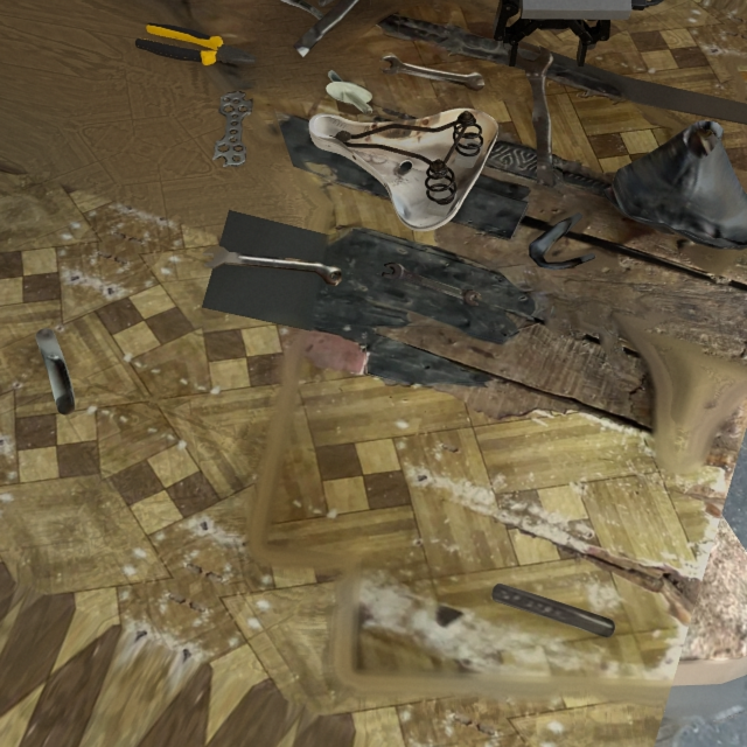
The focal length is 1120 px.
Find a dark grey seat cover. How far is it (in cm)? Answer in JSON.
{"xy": [657, 197], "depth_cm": 148.4}
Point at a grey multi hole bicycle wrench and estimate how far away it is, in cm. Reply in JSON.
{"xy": [232, 98], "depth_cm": 160.5}
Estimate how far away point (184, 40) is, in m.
1.678
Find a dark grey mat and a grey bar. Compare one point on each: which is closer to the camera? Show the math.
Dark grey mat: pixel (272, 305), depth ≈ 139.0 cm
Grey bar: pixel (521, 602), depth ≈ 114.6 cm
Depths: 114.6 < 139.0
Answer: grey bar
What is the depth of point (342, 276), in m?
1.417
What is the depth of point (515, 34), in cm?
147.5
